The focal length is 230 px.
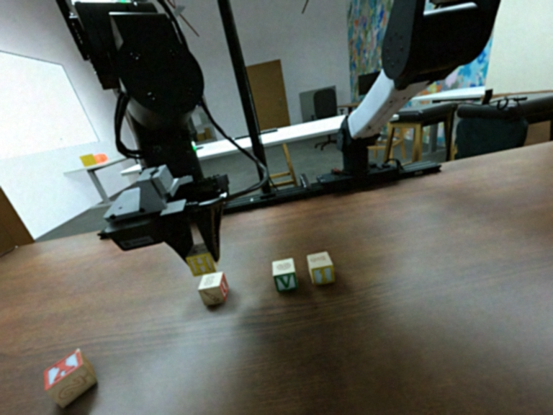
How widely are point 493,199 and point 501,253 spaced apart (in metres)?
0.174

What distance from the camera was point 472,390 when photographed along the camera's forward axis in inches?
6.96

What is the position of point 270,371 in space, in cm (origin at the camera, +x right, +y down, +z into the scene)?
(-0.6, 15.9, 21.9)

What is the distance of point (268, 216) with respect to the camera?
535 millimetres

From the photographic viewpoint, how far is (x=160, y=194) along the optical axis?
6.88 inches

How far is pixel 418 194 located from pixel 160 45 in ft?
1.711

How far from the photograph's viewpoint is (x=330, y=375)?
0.206 meters

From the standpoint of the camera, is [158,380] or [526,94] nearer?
[158,380]

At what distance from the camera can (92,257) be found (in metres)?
0.515

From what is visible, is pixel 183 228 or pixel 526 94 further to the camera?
pixel 526 94

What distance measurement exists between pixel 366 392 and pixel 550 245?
12.51 inches

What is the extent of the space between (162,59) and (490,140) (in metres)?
1.718

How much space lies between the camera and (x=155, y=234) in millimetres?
181

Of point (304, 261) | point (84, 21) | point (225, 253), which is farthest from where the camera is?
point (225, 253)

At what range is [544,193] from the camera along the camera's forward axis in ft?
1.324

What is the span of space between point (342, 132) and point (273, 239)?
0.973 ft

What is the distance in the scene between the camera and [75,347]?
0.951ft

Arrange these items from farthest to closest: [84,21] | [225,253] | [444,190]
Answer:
[444,190] > [225,253] > [84,21]

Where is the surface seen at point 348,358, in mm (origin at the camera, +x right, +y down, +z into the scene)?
(68, 144, 216)

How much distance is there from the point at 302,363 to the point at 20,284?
603 millimetres

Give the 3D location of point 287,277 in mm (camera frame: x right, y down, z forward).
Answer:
(15, 93, 301)

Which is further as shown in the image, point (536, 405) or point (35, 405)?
point (35, 405)

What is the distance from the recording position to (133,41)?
0.153m
